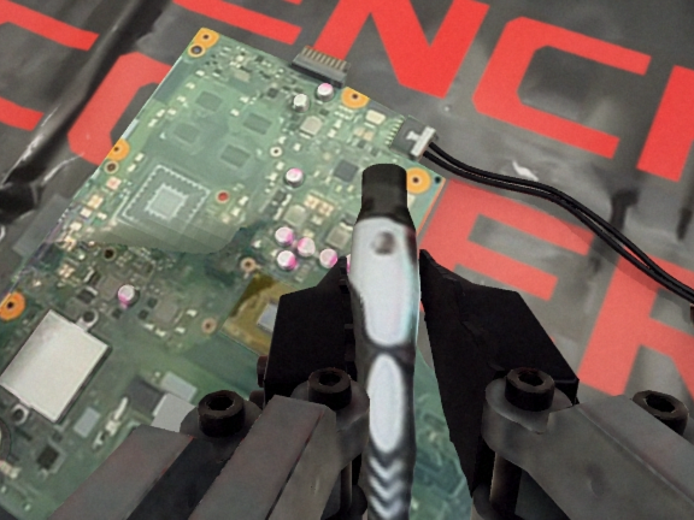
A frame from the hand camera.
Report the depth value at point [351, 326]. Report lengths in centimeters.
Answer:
About 8.3 cm.
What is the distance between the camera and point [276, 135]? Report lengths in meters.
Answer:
About 0.200 m.
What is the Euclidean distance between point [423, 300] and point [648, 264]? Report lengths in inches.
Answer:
About 3.9 in.
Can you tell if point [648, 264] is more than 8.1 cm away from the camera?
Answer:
Yes.
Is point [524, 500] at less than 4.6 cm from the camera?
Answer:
No.
